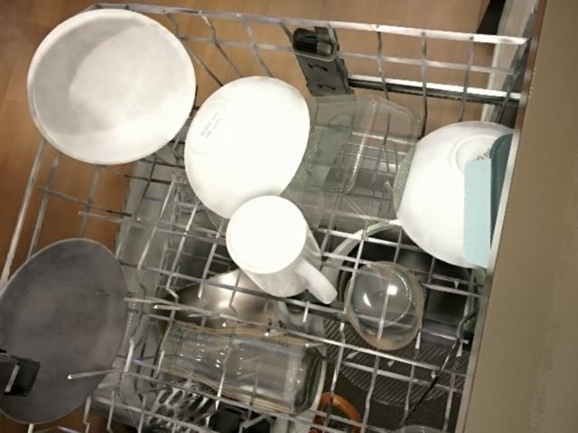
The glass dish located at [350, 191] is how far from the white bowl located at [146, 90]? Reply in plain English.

The segment joining the white bowl located at [146, 90] and the glass dish located at [350, 191] has a length of 27.0 centimetres.

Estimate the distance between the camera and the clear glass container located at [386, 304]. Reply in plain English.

Seen from the camera, the clear glass container located at [386, 304] lies at a depth of 50.6 centimetres.

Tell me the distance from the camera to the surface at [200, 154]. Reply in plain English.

The range from the camera to the surface at [200, 154] is 61.3 centimetres.

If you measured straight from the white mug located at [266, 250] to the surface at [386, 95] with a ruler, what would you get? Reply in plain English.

The Euclidean distance from the white mug located at [266, 250] to the surface at [386, 95] measures 21.8 centimetres.

